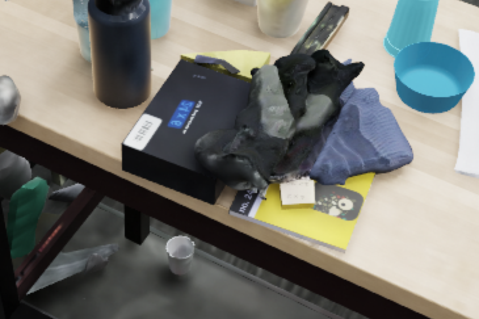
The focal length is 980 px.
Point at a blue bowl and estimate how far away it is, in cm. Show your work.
Pixel: (444, 82)
Edge pixels: (395, 78), (475, 78)
Size in pixels = 475 − 395 = 80 px
Real size ≈ 12.2 cm
Distance from the camera = focal length × real size ÷ size in pixels = 980 × 12.2 ÷ 80 = 149.4 cm
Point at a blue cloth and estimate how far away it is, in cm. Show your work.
Pixel: (366, 126)
Edge pixels: (332, 128), (407, 164)
Size in pixels = √((407 − 332)² + (164 − 128)²) = 83 px
Real size ≈ 11.7 cm
Distance from the camera = focal length × real size ÷ size in pixels = 980 × 11.7 ÷ 83 = 138.1 cm
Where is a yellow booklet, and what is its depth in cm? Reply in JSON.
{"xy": [327, 225], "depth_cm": 130.7}
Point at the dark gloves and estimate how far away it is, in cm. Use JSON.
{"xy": [309, 87], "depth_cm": 140.8}
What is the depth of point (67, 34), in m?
1.536
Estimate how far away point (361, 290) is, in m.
1.328
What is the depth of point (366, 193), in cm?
134.4
